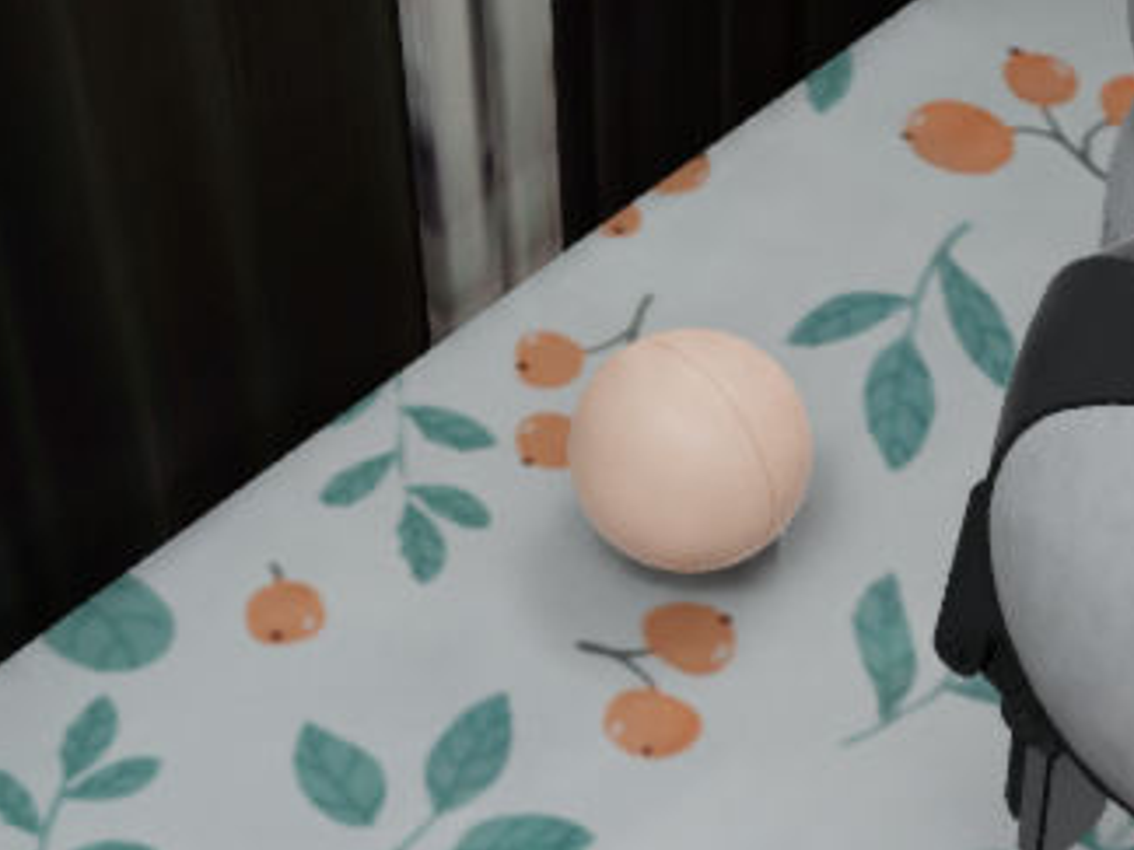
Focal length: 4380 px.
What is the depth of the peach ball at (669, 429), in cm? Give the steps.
Physical size ≈ 6.0 cm
Edge pixels: (604, 364), (776, 536)
Size in the image = sqrt((776 - 604)^2 + (536 - 364)^2) = 243 px
Distance = focal length * physical size / size in the image = 4380 * 6.0 / 243 = 108.1 cm
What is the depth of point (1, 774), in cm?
107.0
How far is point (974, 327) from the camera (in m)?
1.155
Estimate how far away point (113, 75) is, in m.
1.071
